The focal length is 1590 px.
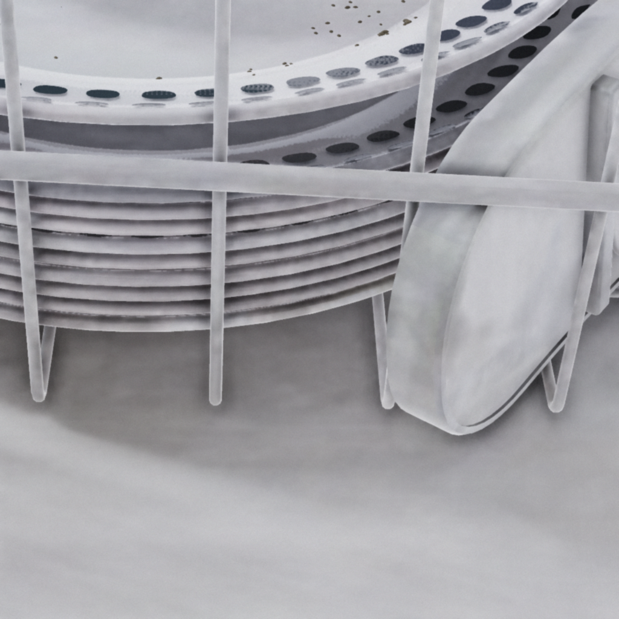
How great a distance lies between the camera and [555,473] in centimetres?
41.1

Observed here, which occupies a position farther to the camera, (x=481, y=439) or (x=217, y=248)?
(x=481, y=439)

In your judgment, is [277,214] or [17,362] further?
[17,362]

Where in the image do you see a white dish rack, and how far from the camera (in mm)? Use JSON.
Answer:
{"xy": [222, 181], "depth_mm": 347}

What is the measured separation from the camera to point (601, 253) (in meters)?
0.42

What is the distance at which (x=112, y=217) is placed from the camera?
14.80 inches

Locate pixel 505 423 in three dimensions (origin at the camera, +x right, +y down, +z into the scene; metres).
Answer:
(0.052, 0.030, 0.424)

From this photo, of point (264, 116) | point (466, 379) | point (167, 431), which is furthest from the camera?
point (167, 431)

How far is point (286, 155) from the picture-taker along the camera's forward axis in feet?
1.29

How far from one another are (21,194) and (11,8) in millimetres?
48

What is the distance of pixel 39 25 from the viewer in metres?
0.42

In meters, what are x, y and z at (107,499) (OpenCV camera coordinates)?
(-0.050, 0.047, 0.397)

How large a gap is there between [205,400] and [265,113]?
0.09 metres

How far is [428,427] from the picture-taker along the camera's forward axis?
0.42 meters

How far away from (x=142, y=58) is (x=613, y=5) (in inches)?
4.74

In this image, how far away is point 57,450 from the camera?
40.8 cm

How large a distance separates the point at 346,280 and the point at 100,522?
0.09 m

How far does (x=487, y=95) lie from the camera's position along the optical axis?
0.42 m
